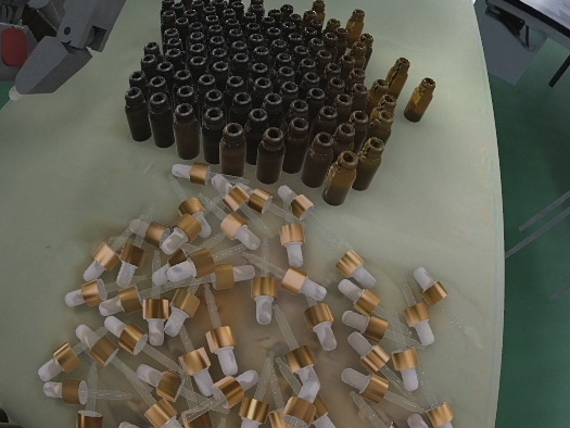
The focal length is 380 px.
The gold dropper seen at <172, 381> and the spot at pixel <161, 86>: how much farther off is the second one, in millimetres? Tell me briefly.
That's about 98 mm.
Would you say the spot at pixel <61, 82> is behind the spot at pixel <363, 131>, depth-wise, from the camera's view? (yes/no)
no
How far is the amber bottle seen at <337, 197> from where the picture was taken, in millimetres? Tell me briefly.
Somewhere near 334 mm.
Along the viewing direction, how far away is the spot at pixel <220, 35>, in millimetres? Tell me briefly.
The camera is 397 mm from the spot at pixel <220, 35>.
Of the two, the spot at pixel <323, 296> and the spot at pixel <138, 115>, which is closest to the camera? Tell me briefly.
The spot at pixel <323, 296> is nearer.
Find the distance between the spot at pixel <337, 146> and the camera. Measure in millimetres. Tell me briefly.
About 331 mm.
